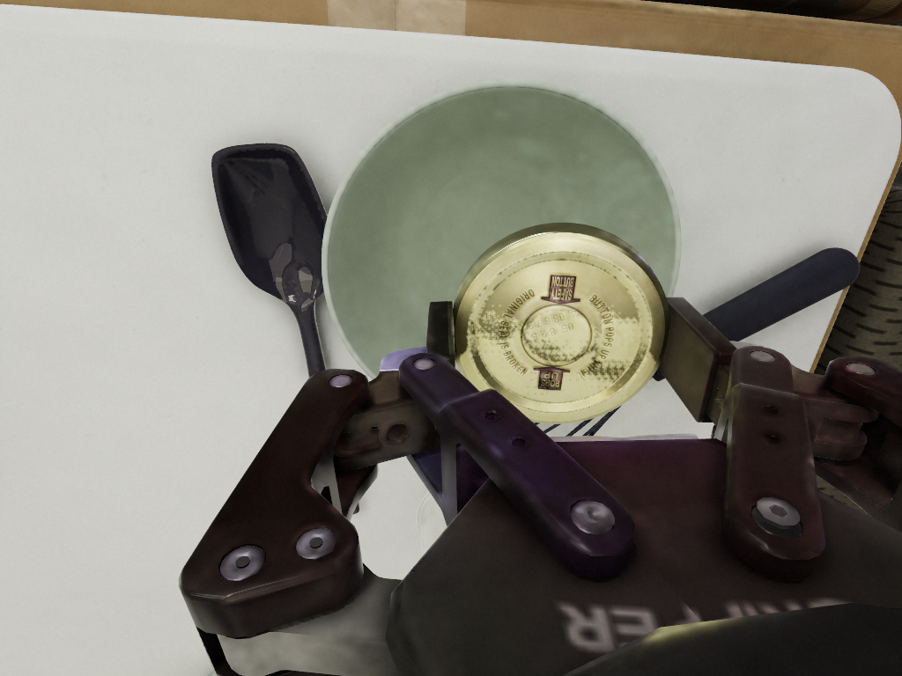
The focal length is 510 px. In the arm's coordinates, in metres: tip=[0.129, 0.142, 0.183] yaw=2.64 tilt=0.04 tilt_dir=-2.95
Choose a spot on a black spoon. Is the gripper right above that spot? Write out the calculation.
Black spoon: at (284, 247)
Spot straight below the gripper: (505, 230)
Gap right in the picture: about -0.118 m
Gap up in the picture: about -0.005 m
Picture right, in the arm's axes = (cos(yaw), sin(yaw)) = (cos(2.64), sin(2.64)) = (-0.877, 0.481)
Picture up, in the arm's axes = (-sin(yaw), cos(yaw)) = (-0.481, -0.877)
Move = gap right * picture right + gap up * picture up = -0.118 * (-0.877, 0.481) + (-0.005) * (-0.481, -0.877) = (0.106, -0.052) m
New position = tip + move = (0.129, 0.142) + (0.106, -0.052) = (0.235, 0.090) m
Length of the move = sqrt(0.106^2 + (-0.052)^2) = 0.118 m
Lined up (within 0.02 m)? 0.118 >= 0.02, so no
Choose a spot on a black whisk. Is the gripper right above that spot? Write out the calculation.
Black whisk: at (826, 272)
Spot straight below the gripper: (505, 230)
Gap right in the picture: about 0.170 m
Gap up in the picture: about -0.024 m
Picture right, in the arm's axes = (cos(yaw), sin(yaw)) = (cos(2.64), sin(2.64)) = (-0.877, 0.481)
Picture up, in the arm's axes = (-sin(yaw), cos(yaw)) = (-0.481, -0.877)
Move = gap right * picture right + gap up * picture up = 0.170 * (-0.877, 0.481) + (-0.024) * (-0.481, -0.877) = (-0.138, 0.103) m
New position = tip + move = (0.129, 0.142) + (-0.138, 0.103) = (-0.009, 0.245) m
Length of the move = sqrt((-0.138)^2 + 0.103^2) = 0.172 m
Lined up (within 0.02 m)? 0.172 >= 0.02, so no
